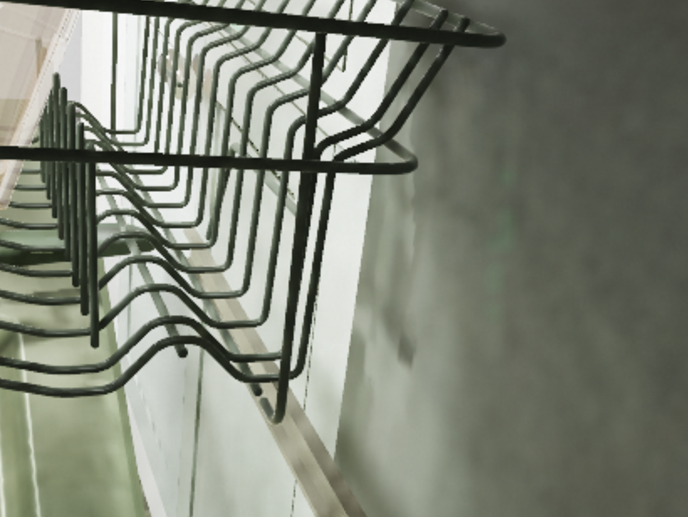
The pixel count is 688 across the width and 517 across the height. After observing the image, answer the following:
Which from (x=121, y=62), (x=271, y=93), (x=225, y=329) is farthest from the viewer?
(x=121, y=62)

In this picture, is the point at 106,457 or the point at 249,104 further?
the point at 106,457

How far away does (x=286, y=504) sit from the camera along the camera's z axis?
0.713 m

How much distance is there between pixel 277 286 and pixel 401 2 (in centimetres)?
34.3

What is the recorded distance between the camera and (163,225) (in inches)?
21.47

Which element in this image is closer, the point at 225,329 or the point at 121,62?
the point at 225,329

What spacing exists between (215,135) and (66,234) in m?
0.389

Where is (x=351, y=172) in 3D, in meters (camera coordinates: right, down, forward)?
(0.003, -0.028, 0.330)

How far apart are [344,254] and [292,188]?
0.114 meters

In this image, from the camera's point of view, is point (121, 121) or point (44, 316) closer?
point (44, 316)

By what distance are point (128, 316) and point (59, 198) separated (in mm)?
832

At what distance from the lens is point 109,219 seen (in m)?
1.448

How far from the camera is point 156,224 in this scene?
1.783 feet

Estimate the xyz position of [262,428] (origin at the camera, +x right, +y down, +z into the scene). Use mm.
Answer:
(-62, 131, 776)

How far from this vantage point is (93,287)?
40.8cm

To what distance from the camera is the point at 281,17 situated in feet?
0.993

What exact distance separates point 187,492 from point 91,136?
1.361 metres

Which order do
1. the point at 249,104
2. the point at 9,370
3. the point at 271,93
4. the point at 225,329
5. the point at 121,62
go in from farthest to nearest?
the point at 121,62
the point at 9,370
the point at 271,93
the point at 249,104
the point at 225,329

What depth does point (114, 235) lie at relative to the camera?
47.0 cm

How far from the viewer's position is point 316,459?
409 mm

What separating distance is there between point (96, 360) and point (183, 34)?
0.333m

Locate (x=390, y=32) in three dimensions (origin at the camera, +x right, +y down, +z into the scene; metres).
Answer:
(0.014, -0.069, 0.315)

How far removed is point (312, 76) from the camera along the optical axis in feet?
1.040
